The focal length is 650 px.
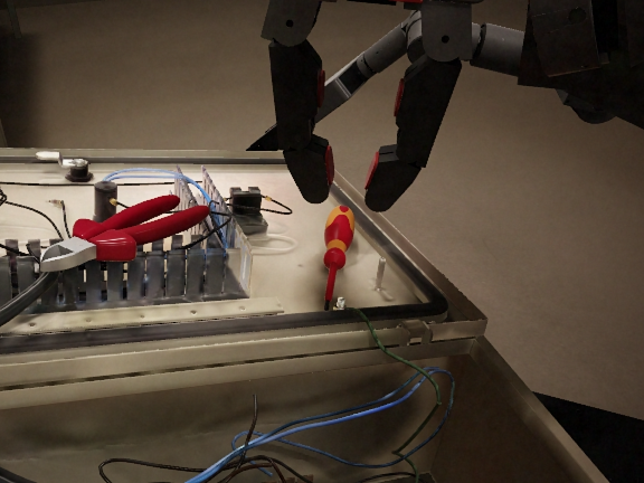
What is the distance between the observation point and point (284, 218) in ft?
2.207

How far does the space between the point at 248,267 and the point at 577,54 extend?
0.995ft

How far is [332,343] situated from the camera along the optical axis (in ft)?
1.561

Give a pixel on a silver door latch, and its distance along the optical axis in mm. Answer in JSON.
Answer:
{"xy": [44, 155], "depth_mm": 662}

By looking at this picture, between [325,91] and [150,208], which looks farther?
[325,91]

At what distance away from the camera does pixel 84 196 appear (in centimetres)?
65.0

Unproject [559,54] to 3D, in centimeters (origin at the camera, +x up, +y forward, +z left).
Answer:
(8.0, 28.3, -10.2)

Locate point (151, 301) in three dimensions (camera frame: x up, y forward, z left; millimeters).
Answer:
(-46, 489, 130)

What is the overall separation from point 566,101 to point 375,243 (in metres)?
0.555

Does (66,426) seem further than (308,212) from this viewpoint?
No

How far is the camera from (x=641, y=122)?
0.637 meters

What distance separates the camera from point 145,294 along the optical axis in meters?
0.483

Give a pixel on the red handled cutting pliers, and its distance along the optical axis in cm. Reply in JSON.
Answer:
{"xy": [115, 242], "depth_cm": 44.0}

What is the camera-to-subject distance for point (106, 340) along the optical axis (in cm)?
43.2

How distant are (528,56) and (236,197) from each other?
0.935 feet

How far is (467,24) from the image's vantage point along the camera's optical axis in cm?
49.3

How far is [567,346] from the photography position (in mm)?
1970

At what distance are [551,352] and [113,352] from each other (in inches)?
68.27

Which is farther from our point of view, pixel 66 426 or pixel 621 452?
pixel 621 452
